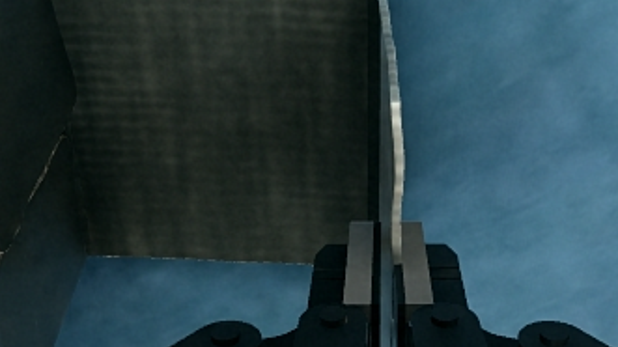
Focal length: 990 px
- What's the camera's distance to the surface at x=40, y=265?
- 10in
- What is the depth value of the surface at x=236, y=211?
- 11in
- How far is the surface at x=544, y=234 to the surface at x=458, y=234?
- 1in
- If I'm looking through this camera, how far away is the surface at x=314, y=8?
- 10in
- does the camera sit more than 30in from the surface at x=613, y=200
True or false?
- False
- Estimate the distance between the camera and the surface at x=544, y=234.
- 12in
